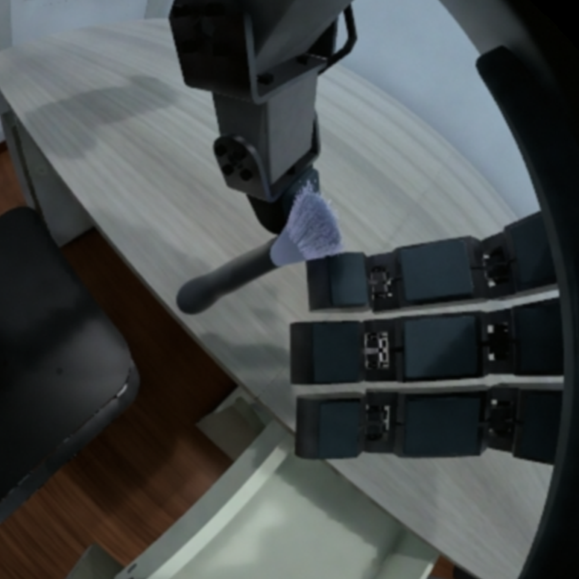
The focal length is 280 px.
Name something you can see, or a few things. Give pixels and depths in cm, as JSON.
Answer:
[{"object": "brush", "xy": [316, 242], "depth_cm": 9.4}, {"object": "grey desk panel", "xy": [26, 178], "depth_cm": 53.3}]

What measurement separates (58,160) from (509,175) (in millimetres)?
1455

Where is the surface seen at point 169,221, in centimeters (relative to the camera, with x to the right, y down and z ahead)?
(-9.8, -5.8, 21.6)

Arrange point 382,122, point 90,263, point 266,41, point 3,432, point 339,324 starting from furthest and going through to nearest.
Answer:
point 90,263 → point 382,122 → point 3,432 → point 339,324 → point 266,41

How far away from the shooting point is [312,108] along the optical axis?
0.081 meters

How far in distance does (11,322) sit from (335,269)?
1.948 feet

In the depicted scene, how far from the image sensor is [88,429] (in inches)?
18.04

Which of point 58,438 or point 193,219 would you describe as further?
point 58,438

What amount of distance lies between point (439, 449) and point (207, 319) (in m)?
0.158

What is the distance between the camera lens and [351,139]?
45.3cm

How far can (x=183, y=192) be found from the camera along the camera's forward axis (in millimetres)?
238

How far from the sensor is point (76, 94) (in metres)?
0.268

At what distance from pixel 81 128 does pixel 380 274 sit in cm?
35.7

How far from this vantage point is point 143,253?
19.3cm

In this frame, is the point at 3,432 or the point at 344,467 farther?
the point at 3,432

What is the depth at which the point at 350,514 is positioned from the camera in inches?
10.05

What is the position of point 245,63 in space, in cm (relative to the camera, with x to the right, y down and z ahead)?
(-0.8, -4.7, 4.6)

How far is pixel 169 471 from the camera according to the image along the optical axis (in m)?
0.658
